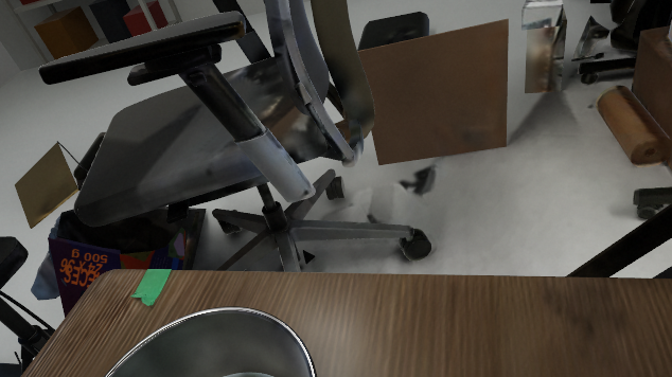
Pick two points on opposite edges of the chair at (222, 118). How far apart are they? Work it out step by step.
Actual size ~ 62.2 cm
Endpoints: (96, 153), (367, 80)
Apparent size = sqrt((367 - 96)**2 + (153 - 80)**2) = 281 px
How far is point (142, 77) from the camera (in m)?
0.630
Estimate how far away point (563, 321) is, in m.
0.239
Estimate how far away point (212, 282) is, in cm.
33.4
